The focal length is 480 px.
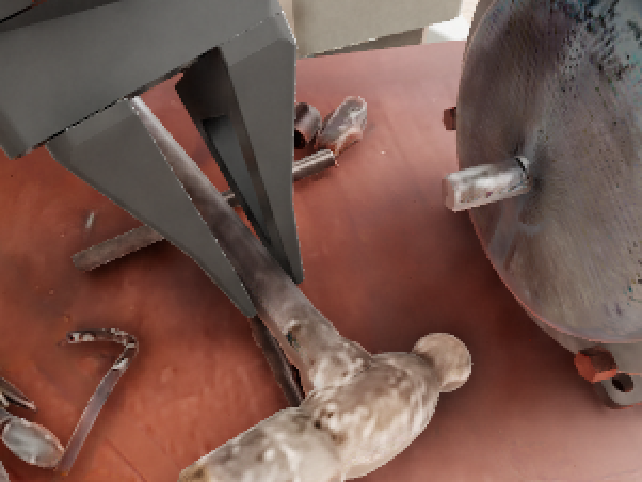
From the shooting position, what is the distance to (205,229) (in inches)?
5.02

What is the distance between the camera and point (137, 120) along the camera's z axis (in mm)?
105

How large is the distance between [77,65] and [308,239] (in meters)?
0.11

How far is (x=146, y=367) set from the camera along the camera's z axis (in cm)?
16.8

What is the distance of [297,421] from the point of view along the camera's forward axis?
12.4 cm

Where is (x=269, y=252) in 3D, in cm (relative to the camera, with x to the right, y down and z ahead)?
(-2.1, 0.6, 17.1)

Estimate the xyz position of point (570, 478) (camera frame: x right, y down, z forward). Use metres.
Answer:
(0.072, 0.073, 0.148)

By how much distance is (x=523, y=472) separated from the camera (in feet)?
0.49

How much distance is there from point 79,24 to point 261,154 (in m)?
0.05

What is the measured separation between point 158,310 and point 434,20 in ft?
1.42

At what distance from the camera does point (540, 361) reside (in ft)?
0.55

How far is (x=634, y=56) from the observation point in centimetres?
9.3

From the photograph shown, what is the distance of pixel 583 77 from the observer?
10.5cm

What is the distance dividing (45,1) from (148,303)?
113mm

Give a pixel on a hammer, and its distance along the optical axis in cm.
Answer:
(340, 384), 13.4 cm
